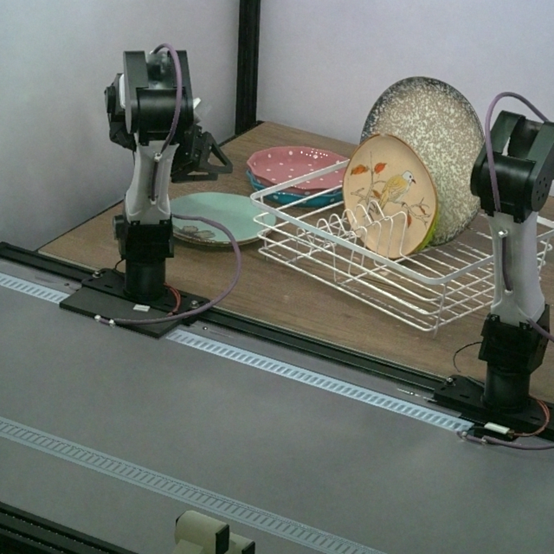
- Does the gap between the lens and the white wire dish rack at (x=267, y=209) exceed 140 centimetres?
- yes
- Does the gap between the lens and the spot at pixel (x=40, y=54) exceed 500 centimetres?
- no
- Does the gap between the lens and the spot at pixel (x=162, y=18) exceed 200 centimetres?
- yes
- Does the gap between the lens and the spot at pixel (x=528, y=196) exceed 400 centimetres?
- no
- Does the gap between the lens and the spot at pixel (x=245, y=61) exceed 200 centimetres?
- yes
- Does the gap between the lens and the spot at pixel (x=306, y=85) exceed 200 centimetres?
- yes
